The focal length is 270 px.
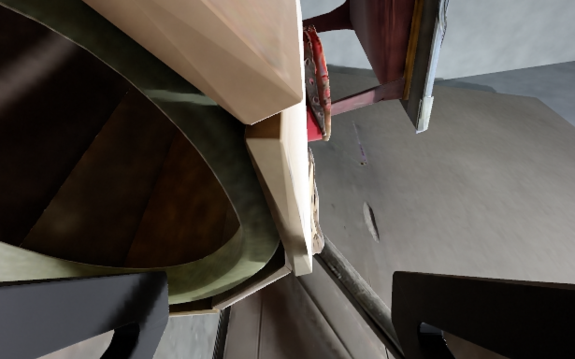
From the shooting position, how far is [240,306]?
0.651m

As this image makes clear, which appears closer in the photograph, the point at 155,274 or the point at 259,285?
the point at 155,274

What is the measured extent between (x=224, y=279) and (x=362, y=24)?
4.044 ft

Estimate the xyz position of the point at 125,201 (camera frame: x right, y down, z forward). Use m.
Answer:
(-0.103, 0.014, 0.174)

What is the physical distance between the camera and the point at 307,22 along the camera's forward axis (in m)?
1.412

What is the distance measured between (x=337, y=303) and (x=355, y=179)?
47.5cm

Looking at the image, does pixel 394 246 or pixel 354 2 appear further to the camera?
pixel 354 2

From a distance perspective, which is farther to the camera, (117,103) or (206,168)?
(117,103)

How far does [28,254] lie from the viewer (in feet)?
0.409

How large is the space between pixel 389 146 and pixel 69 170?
3.911 ft

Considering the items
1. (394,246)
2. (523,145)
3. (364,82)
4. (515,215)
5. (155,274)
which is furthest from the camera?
(364,82)

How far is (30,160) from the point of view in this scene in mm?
158

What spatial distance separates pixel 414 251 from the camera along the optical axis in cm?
82.6

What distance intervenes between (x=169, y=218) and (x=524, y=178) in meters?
1.461

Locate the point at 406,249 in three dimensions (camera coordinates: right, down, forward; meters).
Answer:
(0.358, 0.210, 0.827)

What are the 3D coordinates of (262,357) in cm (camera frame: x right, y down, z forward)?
(-5.4, 38.1, 58.1)

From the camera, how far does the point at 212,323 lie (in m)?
0.597

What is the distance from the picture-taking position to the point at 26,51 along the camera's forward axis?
163 mm

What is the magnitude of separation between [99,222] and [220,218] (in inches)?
2.80

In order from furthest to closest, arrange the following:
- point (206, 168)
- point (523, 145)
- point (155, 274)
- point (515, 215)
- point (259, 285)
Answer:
point (523, 145) > point (515, 215) > point (206, 168) > point (259, 285) > point (155, 274)

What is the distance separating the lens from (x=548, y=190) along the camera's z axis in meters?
1.119

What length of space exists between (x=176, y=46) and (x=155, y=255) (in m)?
0.144

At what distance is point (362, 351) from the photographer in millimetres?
612
